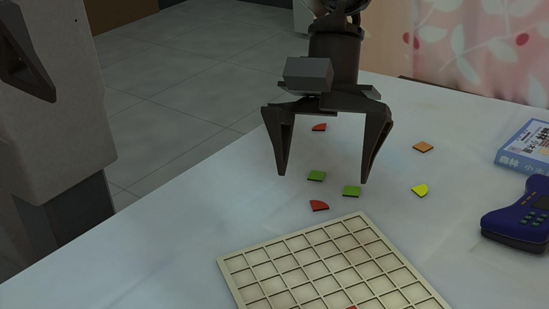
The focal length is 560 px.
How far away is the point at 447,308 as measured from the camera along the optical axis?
64.1 cm

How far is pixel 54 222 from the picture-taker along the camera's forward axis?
91.4 cm

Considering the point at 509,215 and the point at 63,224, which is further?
the point at 63,224

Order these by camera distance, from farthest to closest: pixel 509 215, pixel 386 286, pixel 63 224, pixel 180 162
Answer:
pixel 180 162
pixel 63 224
pixel 509 215
pixel 386 286

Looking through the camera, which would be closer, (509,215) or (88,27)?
(509,215)

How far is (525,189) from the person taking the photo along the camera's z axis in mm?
796

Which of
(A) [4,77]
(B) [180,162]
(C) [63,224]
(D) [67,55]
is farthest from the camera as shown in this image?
(B) [180,162]

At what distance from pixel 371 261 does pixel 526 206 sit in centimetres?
21.9

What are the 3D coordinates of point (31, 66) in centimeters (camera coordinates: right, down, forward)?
(-17.5, -6.3, 40.3)

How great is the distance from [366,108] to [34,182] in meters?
0.536

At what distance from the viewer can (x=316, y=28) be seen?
0.593 metres

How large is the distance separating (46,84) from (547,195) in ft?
2.116

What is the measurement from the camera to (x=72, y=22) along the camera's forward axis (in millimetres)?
823

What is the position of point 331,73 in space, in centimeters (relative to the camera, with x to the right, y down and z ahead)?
(5.4, -7.7, 53.1)

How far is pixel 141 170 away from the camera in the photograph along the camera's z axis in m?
2.373

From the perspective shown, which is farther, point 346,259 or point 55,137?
point 55,137

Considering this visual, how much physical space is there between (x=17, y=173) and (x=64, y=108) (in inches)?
4.66

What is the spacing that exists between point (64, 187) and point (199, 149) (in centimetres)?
159.8

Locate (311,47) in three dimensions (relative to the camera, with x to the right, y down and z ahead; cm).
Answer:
(4.0, -11.6, 60.8)

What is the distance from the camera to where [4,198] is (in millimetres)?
1115

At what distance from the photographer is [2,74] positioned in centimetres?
44.4

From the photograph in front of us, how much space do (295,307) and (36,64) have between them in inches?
16.15

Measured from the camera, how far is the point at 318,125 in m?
1.039
